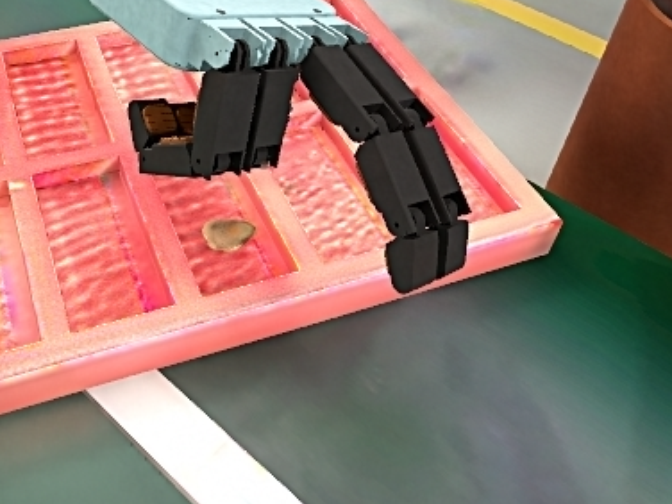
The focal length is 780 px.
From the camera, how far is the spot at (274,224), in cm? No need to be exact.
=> 53
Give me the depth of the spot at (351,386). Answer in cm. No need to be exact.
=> 50
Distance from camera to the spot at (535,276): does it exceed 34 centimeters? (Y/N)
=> Y
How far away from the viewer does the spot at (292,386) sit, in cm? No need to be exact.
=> 50
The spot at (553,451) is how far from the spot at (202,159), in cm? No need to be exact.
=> 28
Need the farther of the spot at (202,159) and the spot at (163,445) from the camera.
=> spot at (163,445)
